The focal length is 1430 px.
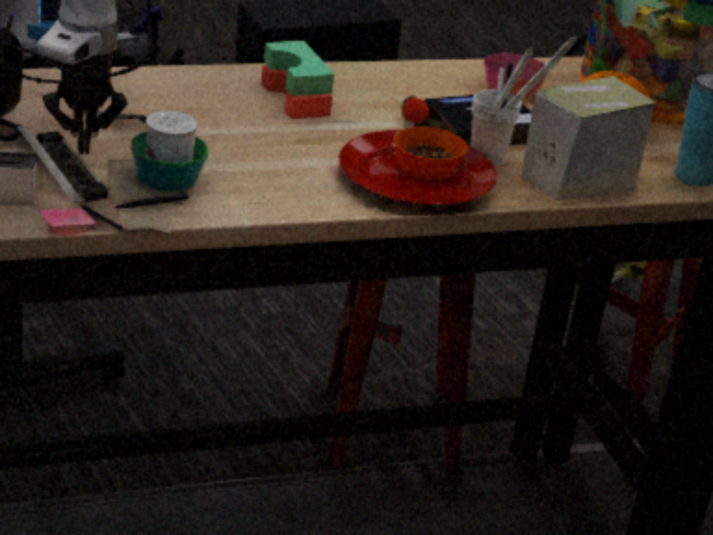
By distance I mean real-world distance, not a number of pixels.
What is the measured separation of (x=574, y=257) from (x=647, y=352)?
1.105 metres

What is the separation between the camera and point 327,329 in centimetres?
375.0

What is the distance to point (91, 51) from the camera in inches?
82.77

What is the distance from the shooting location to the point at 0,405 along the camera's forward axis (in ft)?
10.953

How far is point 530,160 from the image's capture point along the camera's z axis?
93.58 inches

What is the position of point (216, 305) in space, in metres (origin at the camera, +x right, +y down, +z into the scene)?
(-0.372, 0.101, 3.795)

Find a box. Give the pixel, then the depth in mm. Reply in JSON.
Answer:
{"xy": [589, 121], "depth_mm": 2265}

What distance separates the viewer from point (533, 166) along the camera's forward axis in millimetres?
2372

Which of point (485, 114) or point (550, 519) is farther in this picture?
point (550, 519)

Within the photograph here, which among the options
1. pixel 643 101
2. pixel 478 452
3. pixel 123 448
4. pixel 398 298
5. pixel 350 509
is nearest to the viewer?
pixel 643 101

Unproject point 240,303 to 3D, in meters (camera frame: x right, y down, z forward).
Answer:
(-0.309, 0.096, 3.815)

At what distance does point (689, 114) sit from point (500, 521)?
115.1 cm

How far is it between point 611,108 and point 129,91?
0.837 meters

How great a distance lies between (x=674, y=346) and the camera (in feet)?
12.165

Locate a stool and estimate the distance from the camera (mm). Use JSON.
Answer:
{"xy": [348, 365], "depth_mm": 3148}

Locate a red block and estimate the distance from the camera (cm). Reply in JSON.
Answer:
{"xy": [296, 108], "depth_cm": 248.2}

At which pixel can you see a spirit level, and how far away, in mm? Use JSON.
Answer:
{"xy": [56, 151], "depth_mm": 2260}

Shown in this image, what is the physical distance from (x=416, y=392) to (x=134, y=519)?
32.63 inches

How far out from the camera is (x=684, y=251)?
2459 millimetres

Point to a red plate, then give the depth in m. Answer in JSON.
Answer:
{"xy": [368, 160], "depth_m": 2.369}

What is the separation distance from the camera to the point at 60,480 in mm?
3137

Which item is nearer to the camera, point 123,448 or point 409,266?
point 409,266
